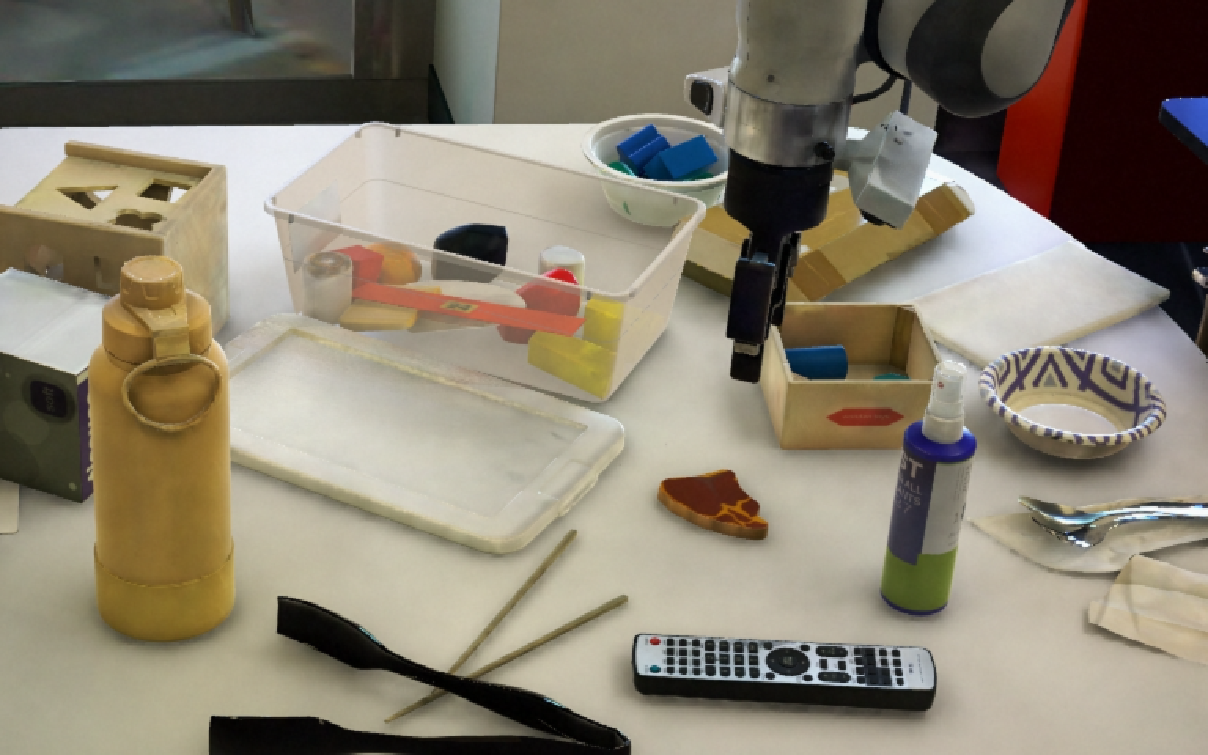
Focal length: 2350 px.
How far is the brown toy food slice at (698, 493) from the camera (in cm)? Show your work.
True size ≈ 8.0 cm
Edges: (660, 482), (759, 512)
Apparent size = √((759 − 660)² + (512 − 482)²) = 103 px
Distance = focal length × true size ÷ apparent size = 2350 × 8.0 ÷ 103 = 182.5 cm
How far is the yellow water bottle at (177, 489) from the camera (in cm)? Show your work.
True size ≈ 8.9 cm
Edges: (94, 493), (231, 488)
Apparent size = √((231 − 94)² + (493 − 488)²) = 137 px
Distance = focal length × true size ÷ apparent size = 2350 × 8.9 ÷ 137 = 152.7 cm
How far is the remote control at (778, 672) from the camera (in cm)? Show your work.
True size ≈ 20.5 cm
Edges: (632, 665), (937, 680)
Apparent size = √((937 − 632)² + (680 − 665)²) = 305 px
Distance = focal length × true size ÷ apparent size = 2350 × 20.5 ÷ 305 = 158.0 cm
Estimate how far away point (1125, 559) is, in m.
1.749
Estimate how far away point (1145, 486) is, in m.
1.852
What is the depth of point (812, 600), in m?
1.689
